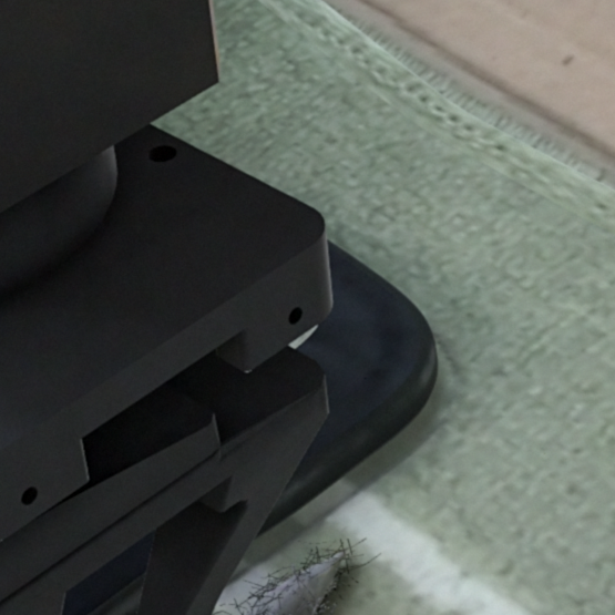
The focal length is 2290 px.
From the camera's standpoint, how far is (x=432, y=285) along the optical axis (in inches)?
19.35

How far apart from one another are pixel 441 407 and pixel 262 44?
0.450 ft

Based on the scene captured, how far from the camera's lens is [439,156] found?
0.522 meters

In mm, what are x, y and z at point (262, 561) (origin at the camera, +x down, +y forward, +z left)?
(49, 442, 9)

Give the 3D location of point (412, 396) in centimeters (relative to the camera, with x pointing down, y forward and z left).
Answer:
(1.8, 45.6, -2.1)

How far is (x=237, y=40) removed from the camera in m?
0.568

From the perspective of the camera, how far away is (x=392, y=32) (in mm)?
564

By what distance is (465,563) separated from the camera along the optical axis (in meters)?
0.433

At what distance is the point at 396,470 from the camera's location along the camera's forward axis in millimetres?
454

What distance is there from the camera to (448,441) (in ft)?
1.500

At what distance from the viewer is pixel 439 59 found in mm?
554

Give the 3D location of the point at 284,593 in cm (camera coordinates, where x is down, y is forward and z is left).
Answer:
(5.3, 42.2, 0.4)

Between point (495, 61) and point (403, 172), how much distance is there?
0.145ft

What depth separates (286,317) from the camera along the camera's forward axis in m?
0.295
